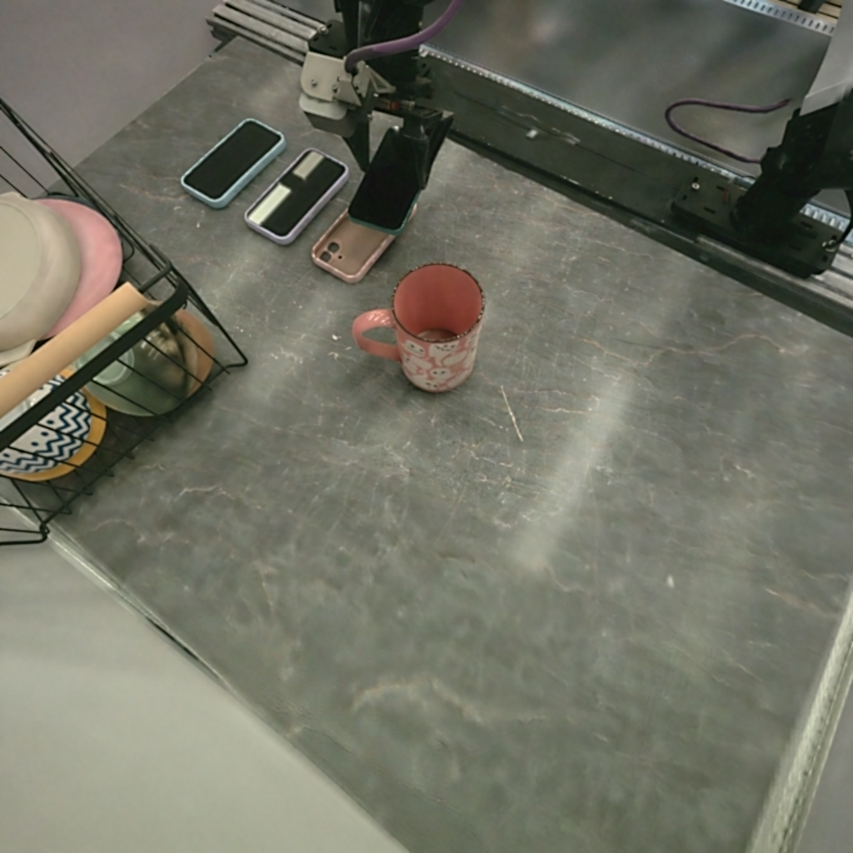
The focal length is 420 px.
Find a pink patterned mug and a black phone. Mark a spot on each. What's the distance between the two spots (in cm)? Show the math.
Pink patterned mug: pixel (437, 301), depth ≈ 45.8 cm
Black phone: pixel (383, 191), depth ≈ 49.8 cm
Offset across the image ≈ 15.7 cm
Depth offset = 49.8 - 45.8 = 4.0 cm
Straight-line distance = √(offset across the image² + depth offset²) = √(15.7² + 4.0²) = 16.2 cm
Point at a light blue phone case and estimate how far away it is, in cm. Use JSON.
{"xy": [216, 202], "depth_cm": 57.2}
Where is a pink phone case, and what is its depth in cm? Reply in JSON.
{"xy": [370, 246], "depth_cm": 55.1}
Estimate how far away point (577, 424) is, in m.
0.47
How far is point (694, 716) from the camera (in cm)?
38.2
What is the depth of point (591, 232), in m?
0.56
